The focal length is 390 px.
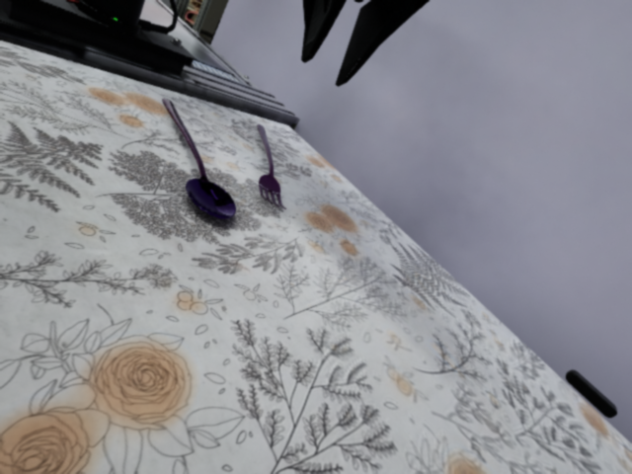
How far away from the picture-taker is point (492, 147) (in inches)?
19.17

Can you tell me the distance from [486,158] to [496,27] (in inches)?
6.34

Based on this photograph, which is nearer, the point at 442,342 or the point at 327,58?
the point at 442,342

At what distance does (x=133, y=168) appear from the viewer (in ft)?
0.912

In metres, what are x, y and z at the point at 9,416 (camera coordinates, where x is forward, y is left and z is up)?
(0.126, 0.100, -0.058)

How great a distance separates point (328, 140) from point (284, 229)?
0.351 meters

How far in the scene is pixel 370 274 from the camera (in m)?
0.347

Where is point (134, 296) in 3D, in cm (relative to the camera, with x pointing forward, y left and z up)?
(19.0, 8.9, -2.9)

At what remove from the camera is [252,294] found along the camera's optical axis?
0.238m

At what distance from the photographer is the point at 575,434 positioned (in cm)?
31.6

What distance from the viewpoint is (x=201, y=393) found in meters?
0.168

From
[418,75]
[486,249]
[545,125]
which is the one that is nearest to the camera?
[545,125]

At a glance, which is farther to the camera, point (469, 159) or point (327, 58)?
point (327, 58)

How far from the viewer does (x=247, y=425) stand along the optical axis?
0.552ft

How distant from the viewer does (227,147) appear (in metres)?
0.401

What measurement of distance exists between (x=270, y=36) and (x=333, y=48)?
0.504 feet

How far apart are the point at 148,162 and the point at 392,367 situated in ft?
0.762
